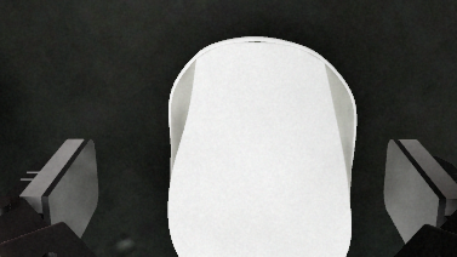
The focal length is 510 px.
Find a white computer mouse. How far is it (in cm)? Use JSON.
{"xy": [269, 97], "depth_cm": 14.5}
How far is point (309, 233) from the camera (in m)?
0.154
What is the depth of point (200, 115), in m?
0.148
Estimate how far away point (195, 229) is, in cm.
15.9
